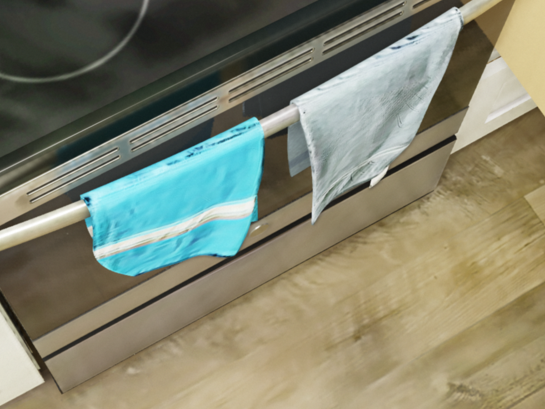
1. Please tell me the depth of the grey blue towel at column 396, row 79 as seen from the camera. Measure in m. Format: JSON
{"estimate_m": 1.33}
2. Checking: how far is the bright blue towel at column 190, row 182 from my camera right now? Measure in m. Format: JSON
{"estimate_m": 1.27}
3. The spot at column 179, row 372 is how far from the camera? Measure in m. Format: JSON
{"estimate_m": 2.01}
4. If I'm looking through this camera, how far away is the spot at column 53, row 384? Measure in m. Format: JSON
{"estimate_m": 2.00}
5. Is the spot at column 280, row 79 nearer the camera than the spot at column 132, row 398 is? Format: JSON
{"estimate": true}
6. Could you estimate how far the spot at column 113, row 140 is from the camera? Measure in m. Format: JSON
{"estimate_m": 1.23}
